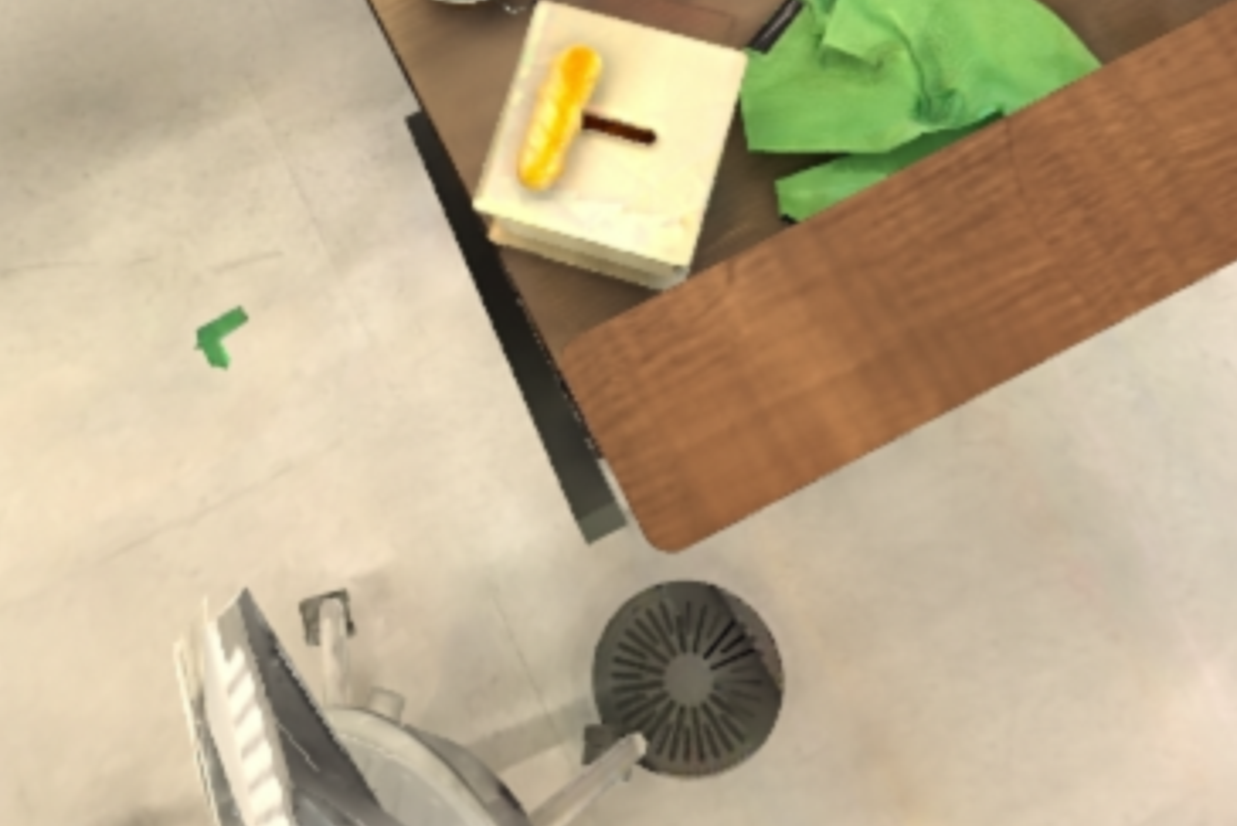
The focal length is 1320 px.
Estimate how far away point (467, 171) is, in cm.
99.1
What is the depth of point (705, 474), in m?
0.810
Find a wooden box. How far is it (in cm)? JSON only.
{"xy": [637, 192], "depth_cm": 86.7}
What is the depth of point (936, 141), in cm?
96.4
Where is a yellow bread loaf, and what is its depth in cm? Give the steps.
Pixel: (542, 161)
Opposite edges: (527, 190), (584, 46)
Size in the image = √((584 − 527)² + (190 − 46)²) = 155 px
Actual size ≈ 10.2 cm
Depth = focal length × actual size / size in the image = 1320 × 10.2 / 155 = 86.9 cm
